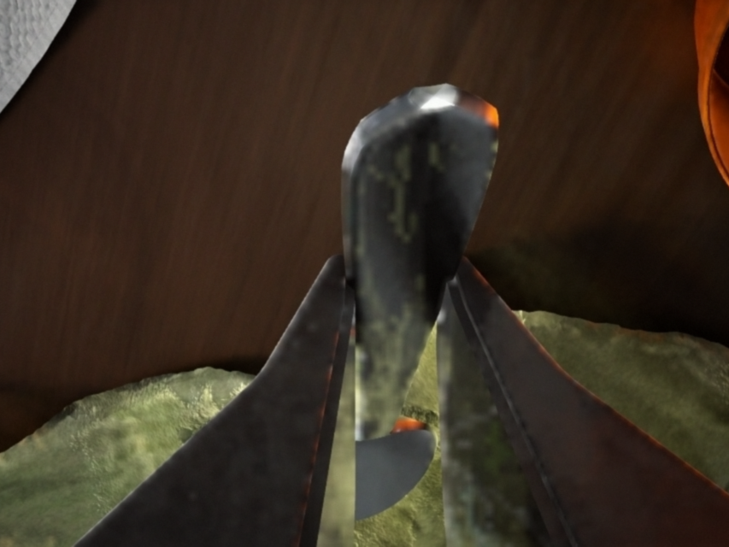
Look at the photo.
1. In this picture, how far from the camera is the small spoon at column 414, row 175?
65mm.
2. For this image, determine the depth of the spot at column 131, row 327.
351mm.
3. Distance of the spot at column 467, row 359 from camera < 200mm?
Yes.
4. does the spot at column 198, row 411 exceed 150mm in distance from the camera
Yes.
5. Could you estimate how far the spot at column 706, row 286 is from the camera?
281mm.
